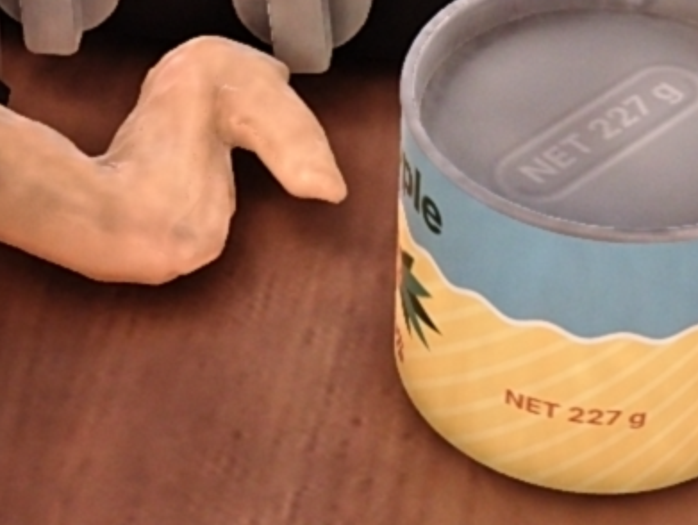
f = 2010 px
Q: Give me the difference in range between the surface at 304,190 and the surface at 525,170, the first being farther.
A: Something like 0.051 m.
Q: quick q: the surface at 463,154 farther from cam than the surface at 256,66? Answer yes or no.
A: no
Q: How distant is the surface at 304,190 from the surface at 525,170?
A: Roughly 0.061 m.
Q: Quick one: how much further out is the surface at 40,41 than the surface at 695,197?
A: 0.086 m farther.
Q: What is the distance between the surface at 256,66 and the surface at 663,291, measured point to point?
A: Close to 0.108 m.
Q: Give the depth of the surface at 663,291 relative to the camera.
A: About 0.286 m.
